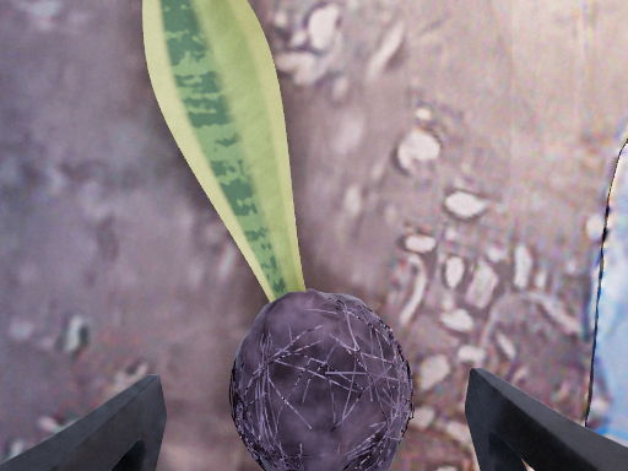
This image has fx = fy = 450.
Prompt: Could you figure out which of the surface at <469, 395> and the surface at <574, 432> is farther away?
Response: The surface at <469, 395>

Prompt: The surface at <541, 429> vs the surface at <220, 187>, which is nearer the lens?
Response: The surface at <541, 429>

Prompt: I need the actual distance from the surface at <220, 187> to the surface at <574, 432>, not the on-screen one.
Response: 9.9 centimeters

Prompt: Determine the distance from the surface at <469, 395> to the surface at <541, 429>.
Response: 3.4 centimeters

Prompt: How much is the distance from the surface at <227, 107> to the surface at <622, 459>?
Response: 12.4 centimeters

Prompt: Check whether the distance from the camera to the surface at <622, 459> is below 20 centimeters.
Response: Yep

